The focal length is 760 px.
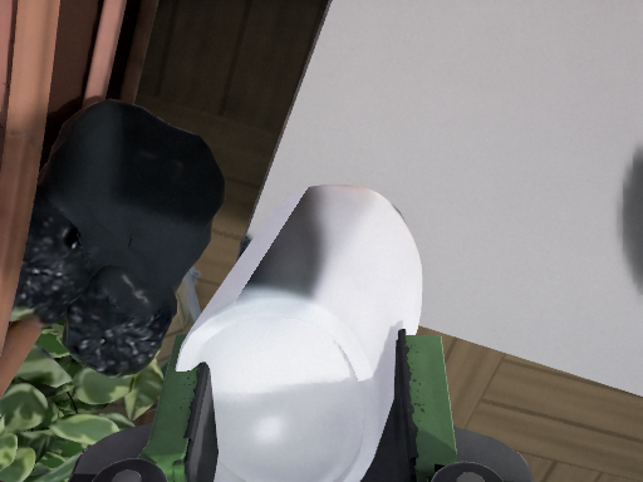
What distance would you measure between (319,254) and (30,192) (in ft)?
0.918

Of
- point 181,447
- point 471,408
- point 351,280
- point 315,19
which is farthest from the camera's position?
point 471,408

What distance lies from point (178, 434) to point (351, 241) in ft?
0.171

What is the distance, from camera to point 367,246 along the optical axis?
157 mm

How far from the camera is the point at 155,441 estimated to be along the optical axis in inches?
4.90

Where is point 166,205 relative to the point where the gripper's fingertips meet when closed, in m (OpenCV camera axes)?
(-0.096, -0.049, 0.325)

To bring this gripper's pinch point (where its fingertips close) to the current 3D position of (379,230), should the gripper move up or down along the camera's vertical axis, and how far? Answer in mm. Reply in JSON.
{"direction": "up", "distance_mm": 29}

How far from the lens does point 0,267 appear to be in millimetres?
387

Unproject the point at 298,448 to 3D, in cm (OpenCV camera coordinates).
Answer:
(-0.5, 4.3, 15.6)

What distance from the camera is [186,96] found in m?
0.694

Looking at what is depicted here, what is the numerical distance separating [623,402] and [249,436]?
803 millimetres

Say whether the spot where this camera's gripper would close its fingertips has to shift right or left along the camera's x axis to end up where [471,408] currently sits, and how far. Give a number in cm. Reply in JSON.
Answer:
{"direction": "right", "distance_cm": 17.3}

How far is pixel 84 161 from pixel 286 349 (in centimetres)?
36.5

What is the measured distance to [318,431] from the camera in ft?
0.505

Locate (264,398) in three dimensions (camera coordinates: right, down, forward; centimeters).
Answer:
(-1.1, 3.1, 15.0)

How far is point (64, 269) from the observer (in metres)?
0.499

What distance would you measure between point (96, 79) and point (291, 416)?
15.99 inches

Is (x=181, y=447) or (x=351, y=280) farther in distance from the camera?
(x=351, y=280)

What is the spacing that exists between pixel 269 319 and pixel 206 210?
1.188 ft

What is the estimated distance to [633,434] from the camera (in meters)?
0.884

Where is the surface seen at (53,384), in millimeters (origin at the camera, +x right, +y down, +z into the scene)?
(-205, 110, 585)

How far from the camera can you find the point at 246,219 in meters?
0.754

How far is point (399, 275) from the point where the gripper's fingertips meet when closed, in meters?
0.028

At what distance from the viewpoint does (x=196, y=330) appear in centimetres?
13.9

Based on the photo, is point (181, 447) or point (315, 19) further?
point (315, 19)

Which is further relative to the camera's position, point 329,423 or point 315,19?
point 315,19

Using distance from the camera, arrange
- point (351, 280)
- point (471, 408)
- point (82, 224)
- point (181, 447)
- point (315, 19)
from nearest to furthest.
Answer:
point (181, 447) → point (351, 280) → point (82, 224) → point (315, 19) → point (471, 408)
